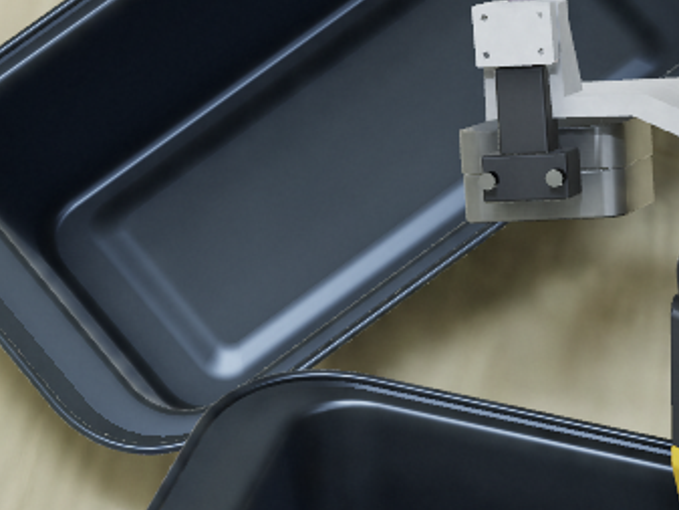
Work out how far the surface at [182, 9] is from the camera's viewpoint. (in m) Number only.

1.39

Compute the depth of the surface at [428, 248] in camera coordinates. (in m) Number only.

1.34

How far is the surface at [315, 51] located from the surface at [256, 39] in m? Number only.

0.02

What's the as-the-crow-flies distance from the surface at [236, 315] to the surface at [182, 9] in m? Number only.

0.09

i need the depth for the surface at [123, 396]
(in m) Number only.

1.32

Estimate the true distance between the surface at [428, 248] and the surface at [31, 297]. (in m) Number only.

0.11

